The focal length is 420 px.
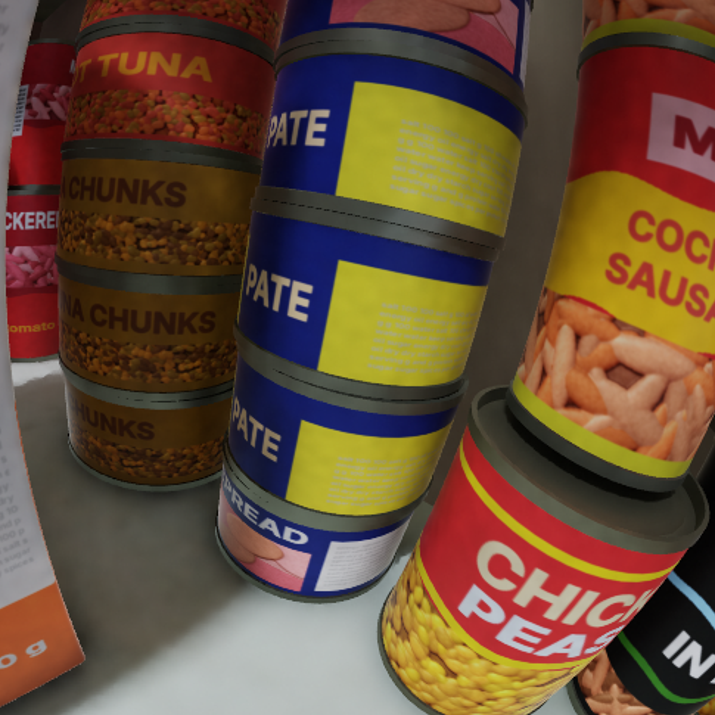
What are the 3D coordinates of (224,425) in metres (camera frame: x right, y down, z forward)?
(-0.048, 0.025, 0.148)

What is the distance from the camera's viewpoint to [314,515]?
9.7 centimetres

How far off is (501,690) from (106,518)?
0.129m

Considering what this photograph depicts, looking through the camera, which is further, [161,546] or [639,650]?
[161,546]

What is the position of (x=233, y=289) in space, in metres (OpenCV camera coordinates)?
(-0.039, -0.022, 0.128)

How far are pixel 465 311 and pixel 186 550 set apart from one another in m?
0.108

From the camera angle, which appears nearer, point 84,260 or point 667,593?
point 667,593

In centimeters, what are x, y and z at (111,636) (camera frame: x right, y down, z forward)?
(-6.1, 7.4, 7.9)

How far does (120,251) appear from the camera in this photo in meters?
0.103

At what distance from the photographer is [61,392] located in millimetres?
175

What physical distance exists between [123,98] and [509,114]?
0.098 meters

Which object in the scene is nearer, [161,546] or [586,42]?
[586,42]

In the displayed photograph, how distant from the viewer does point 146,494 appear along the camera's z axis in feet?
0.438

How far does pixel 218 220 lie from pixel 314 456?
7.3cm

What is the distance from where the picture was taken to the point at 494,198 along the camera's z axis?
0.081 m

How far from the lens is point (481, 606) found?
0.237 feet

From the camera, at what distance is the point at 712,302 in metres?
0.058

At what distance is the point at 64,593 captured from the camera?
8.4cm

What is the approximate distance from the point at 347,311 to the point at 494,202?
3.9 cm

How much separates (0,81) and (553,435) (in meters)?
0.105

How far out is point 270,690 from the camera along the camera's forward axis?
80 millimetres
